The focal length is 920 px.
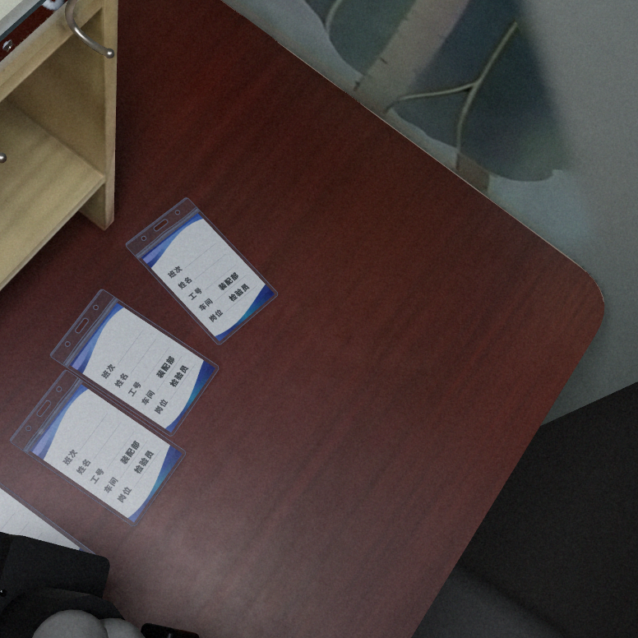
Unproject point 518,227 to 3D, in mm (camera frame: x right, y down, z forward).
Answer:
(184, -85, 856)

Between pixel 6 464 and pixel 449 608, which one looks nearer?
pixel 6 464

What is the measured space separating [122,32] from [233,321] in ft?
0.955

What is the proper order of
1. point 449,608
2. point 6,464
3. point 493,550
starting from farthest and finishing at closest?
point 493,550
point 449,608
point 6,464

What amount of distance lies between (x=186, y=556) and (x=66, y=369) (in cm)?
17.4

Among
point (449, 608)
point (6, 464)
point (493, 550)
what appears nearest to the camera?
point (6, 464)

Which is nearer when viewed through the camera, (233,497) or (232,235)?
(233,497)

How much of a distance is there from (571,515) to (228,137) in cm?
103.3

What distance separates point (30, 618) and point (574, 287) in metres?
0.571

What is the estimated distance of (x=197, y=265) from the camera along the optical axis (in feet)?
2.538

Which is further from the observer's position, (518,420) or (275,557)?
(518,420)

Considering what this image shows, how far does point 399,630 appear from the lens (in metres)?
0.718

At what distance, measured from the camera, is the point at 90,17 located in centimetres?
48.3

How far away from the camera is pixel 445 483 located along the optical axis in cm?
76.4

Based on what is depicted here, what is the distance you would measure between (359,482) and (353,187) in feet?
0.869

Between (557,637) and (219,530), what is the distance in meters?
0.776

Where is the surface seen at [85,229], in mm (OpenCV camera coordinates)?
(-195, -75, 764)

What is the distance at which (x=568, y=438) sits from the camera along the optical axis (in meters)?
1.615

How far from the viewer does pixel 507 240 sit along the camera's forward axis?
33.42 inches

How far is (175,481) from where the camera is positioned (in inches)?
28.19

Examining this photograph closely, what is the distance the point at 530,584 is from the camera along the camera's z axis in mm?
1519

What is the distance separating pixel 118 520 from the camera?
0.698m

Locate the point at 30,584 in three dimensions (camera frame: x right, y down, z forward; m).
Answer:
(-0.157, 0.145, 0.495)
